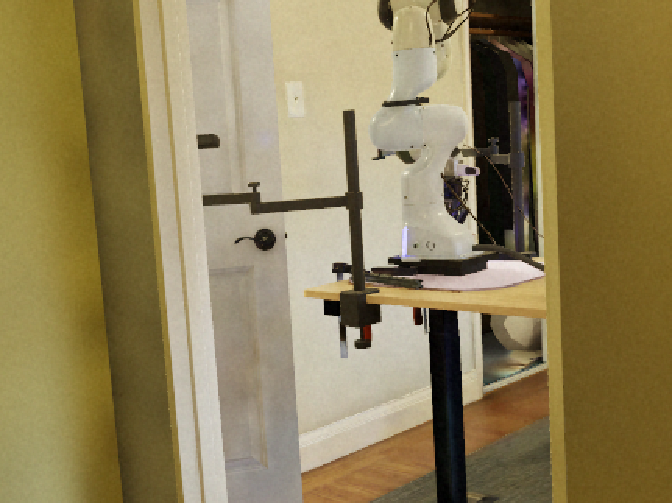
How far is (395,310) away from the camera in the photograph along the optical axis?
146.45 inches

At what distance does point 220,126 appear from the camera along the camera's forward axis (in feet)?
8.626

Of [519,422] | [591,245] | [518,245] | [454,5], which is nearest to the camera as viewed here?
[591,245]

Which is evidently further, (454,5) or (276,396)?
(276,396)

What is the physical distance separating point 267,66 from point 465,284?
35.95 inches

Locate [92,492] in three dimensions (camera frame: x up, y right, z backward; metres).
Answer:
(-0.471, -0.474, -1.785)

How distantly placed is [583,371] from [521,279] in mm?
1113

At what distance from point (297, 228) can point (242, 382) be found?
29.93 inches

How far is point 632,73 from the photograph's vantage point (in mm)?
1020

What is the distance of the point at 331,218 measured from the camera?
343.0 centimetres

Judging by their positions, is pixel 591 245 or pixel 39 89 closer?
pixel 591 245

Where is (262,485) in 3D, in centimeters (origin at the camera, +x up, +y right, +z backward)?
(-70.1, -22.0, -276.7)

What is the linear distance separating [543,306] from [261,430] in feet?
3.800

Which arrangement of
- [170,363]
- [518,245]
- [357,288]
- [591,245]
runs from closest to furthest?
1. [591,245]
2. [170,363]
3. [357,288]
4. [518,245]

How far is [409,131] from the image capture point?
92.50 inches

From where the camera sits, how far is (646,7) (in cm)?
100.1

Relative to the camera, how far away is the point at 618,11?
1022 millimetres

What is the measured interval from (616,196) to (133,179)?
0.921m

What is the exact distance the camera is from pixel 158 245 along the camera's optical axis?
64.66 inches

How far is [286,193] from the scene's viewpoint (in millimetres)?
3256

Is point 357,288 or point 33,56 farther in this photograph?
point 357,288

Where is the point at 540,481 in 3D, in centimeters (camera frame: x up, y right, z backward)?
(-77.0, 68.0, -311.9)

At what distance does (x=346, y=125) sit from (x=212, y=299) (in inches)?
31.02
